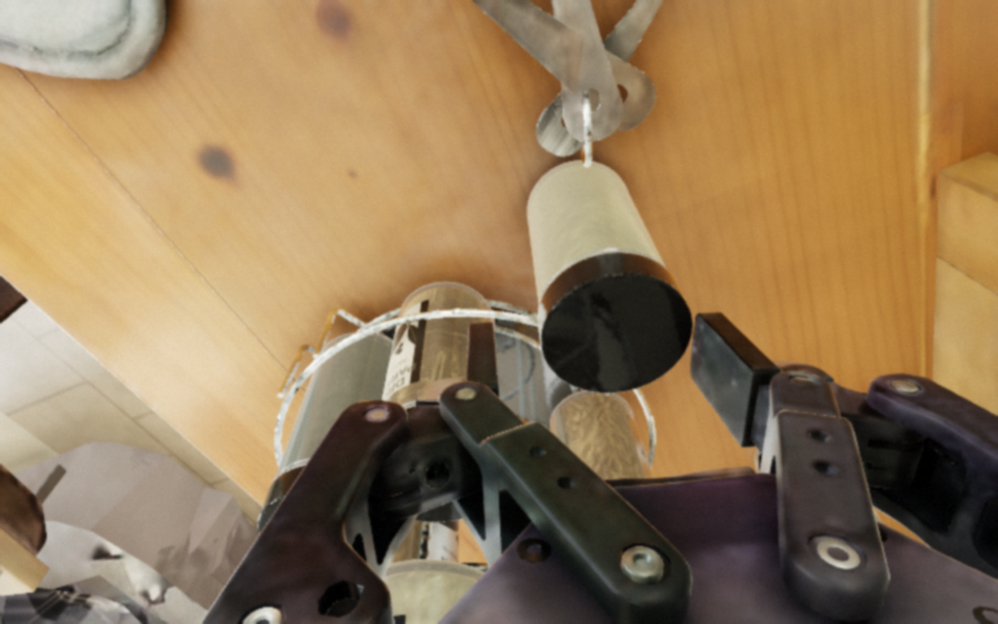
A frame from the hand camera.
1. The steel measuring cup at 573,104 — how far ahead of the fingertips along the approach axis?
(a) 8 cm
(b) 4 cm
b
2. How far left or right of the fingertips is the large steel measuring cup at 528,17? Roughly is fine.
left by 2 cm
3. To get my fingers lined up with pixel 775,212, which way and how far do I move sideways?
(a) left by 9 cm
(b) right by 9 cm
b
4. How far do the arm's fingertips sit from the glass jar at 581,199?
(a) 11 cm
(b) 6 cm
(c) 20 cm
(d) 39 cm
b
5. On the wrist camera, does the arm need to shift up or down to be pointed dead at the steel measuring cup at 573,104?
(a) up
(b) down
a
